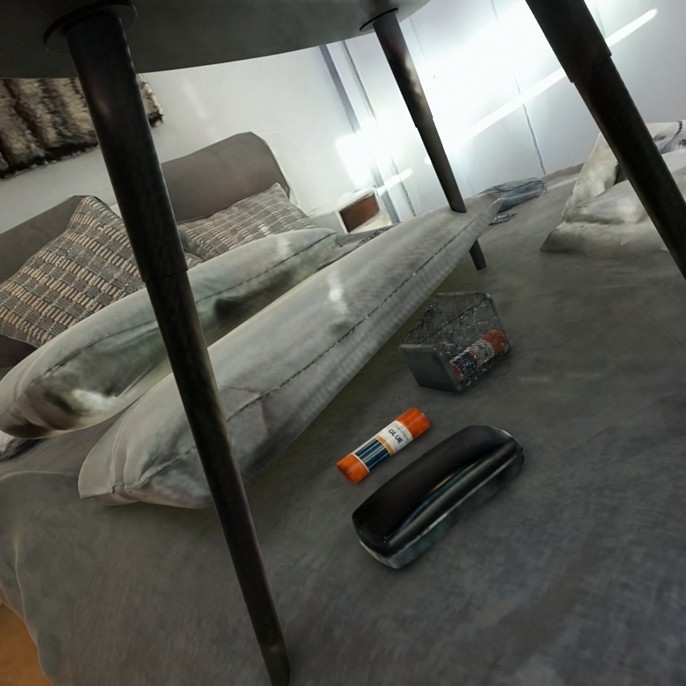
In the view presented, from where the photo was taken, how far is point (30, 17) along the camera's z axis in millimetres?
268

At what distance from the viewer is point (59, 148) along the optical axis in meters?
1.75

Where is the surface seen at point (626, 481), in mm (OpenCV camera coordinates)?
(219, 107, 384)

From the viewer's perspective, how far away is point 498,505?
411 millimetres

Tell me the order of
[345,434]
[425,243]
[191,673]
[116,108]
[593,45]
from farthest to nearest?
[425,243]
[345,434]
[191,673]
[593,45]
[116,108]

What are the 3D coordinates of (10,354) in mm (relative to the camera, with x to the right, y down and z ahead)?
(-967, 34, 1449)

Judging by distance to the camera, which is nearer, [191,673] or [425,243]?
[191,673]

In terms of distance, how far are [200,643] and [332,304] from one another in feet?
1.33

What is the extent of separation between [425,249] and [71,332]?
1.723 ft

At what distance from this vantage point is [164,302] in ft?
1.09

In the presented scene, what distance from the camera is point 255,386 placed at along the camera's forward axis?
1.800 ft

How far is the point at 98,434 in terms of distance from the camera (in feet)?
3.58

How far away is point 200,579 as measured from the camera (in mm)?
517

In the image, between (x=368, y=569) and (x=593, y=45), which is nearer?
(x=593, y=45)

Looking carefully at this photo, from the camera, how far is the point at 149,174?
0.32 m

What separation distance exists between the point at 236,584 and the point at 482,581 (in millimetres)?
247

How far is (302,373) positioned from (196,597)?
0.845ft
